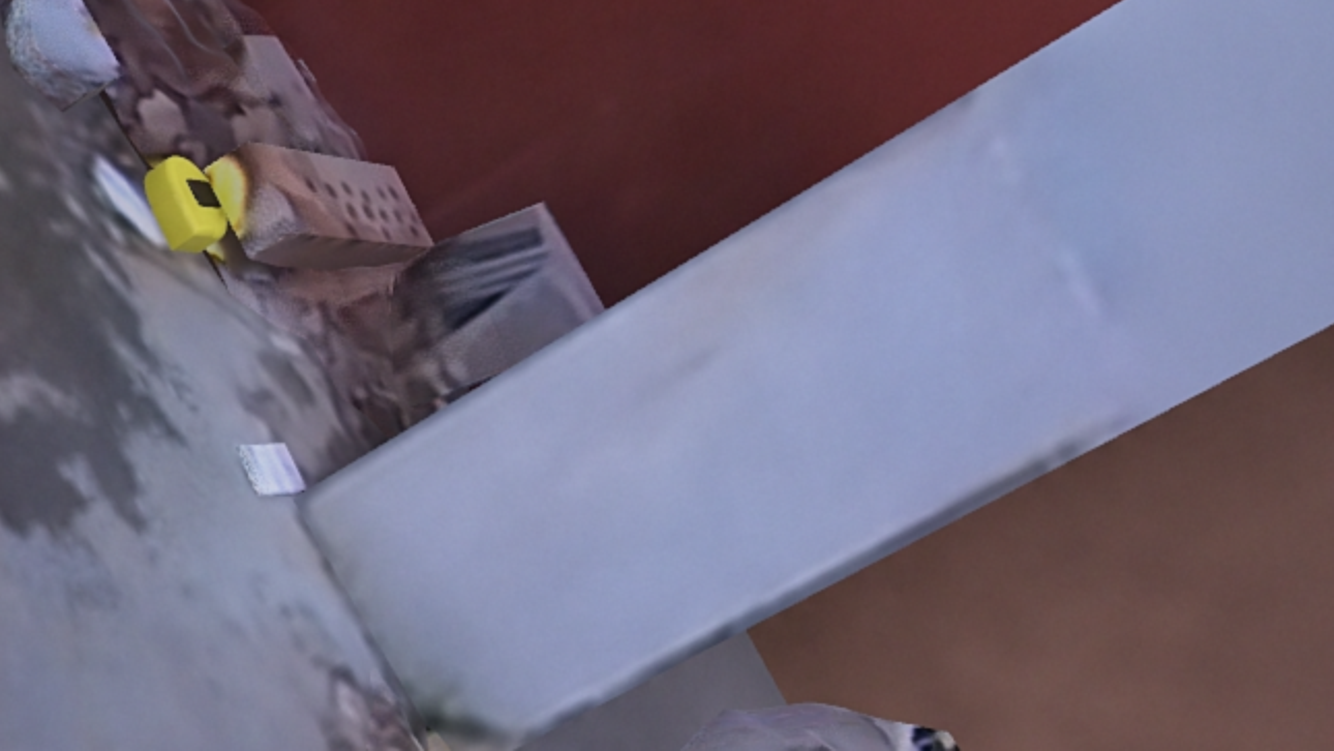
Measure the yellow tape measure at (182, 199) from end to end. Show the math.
True span ~ 7.9 cm
Endpoints: (163, 161), (206, 247)
Span in pixels = sqrt((206 - 163)**2 + (247 - 161)**2) = 96 px
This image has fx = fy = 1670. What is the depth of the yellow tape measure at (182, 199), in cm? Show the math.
Depth = focal length * true span / span in pixels = 1670 * 7.9 / 96 = 137.4 cm
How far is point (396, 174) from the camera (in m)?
1.645
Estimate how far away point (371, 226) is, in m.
1.522
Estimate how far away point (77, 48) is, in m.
1.329
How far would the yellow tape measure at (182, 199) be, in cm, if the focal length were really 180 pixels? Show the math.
Depth = focal length * true span / span in pixels = 180 * 7.9 / 96 = 14.8 cm
